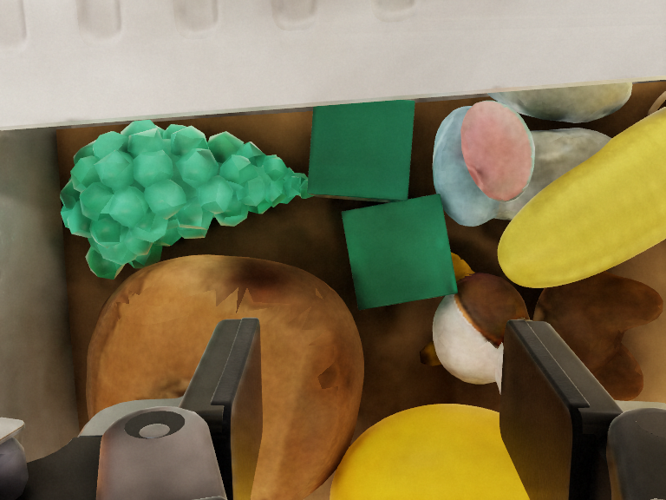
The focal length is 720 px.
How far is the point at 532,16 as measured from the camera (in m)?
0.132

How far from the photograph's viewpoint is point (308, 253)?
0.789ft

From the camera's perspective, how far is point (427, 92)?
0.134 m

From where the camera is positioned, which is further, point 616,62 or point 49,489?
point 616,62

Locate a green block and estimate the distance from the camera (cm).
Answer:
(404, 239), 21.0 cm

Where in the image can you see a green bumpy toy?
(173, 197)

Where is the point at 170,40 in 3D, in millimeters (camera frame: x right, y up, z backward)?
(-30, 39, -135)

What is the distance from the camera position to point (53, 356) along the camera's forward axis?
225 millimetres

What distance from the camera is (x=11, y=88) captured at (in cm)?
13.8

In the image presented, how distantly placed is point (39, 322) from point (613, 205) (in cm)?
16.8

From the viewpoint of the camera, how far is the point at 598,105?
8.09 inches

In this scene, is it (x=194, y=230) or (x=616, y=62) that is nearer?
(x=616, y=62)

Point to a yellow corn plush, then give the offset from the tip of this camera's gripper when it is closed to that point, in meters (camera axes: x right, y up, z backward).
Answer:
[614, 220], offset (0.066, 0.031, -0.064)

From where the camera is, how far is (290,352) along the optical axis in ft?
0.610

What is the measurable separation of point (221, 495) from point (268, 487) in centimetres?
12.8

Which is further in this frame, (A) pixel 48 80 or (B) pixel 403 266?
(B) pixel 403 266

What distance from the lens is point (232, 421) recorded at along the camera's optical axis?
90 millimetres

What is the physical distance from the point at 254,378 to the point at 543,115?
13.4cm

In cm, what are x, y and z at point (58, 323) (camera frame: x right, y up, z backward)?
(-8.7, -2.3, -23.0)

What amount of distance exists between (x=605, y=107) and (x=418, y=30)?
9.6cm
